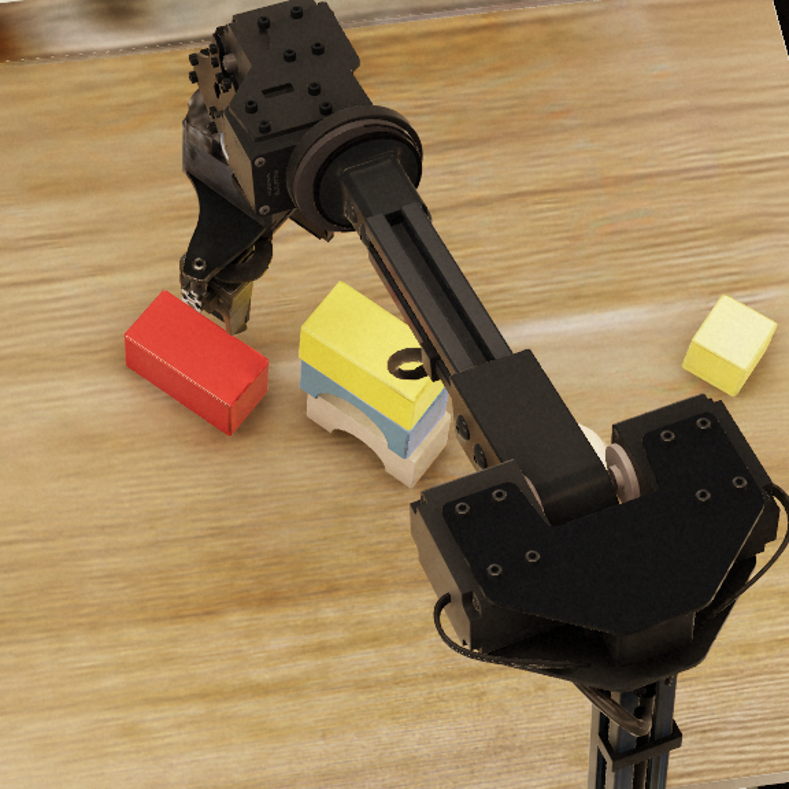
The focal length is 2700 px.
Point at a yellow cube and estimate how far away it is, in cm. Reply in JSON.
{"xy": [728, 340], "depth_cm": 124.3}
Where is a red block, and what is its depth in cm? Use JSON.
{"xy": [204, 380], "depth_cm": 121.7}
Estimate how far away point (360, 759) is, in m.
1.175
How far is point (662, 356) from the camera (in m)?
1.269
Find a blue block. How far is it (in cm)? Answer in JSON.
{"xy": [392, 430], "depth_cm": 119.0}
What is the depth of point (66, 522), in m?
1.218
